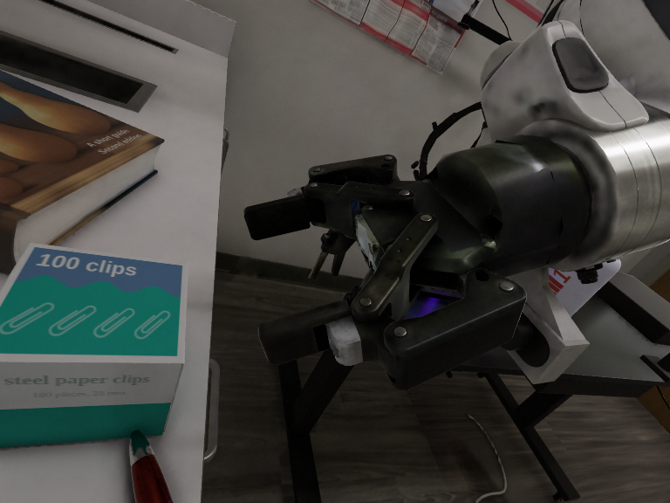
1. distance from point (169, 134) to the red pen located at (146, 486) in metres?
0.446
2. How distant is point (372, 208) from point (29, 53) in metres?
0.671
3. Is the red pen located at (146, 486) nearer to the camera than point (169, 134), or the other way round?
red pen located at (146, 486)
4. Depth-wise, which is further back, point (29, 53) or point (298, 273)?
point (298, 273)
5. Please report the distance between the lens and point (575, 154). (Unit: metres)
0.177
6. Estimate how far point (238, 142) lies from point (298, 273) in the physical scene. (Unit: metres)
0.697
7. depth of point (58, 493)
(Unit: metres)
0.150
